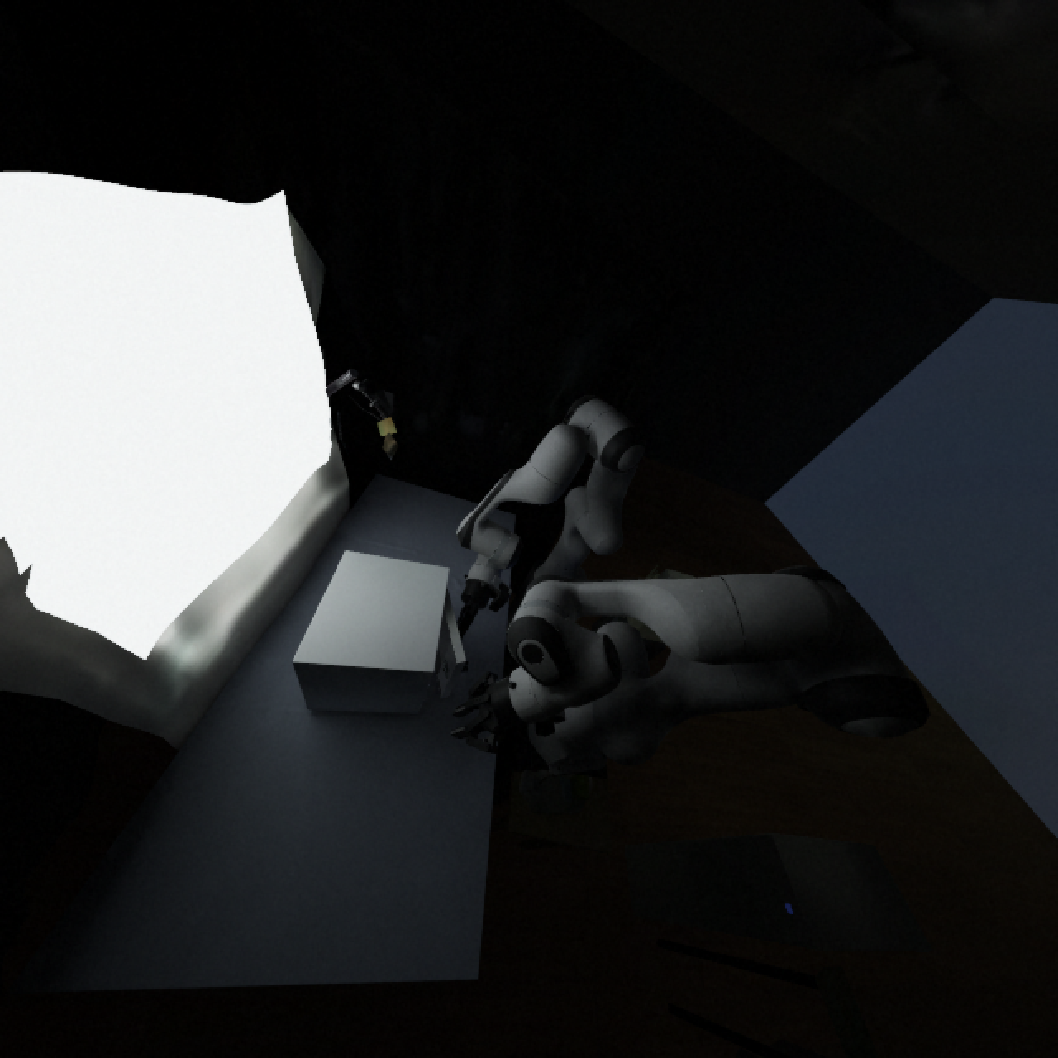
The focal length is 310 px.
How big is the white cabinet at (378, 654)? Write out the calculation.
Physical size ~ 34.4 cm
Edges: (377, 712), (382, 557)
Size in the image = sqrt((382 - 377)**2 + (712 - 557)**2) = 155 px
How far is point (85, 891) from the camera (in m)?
0.445
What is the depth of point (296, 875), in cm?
51.8
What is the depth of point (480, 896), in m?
0.572
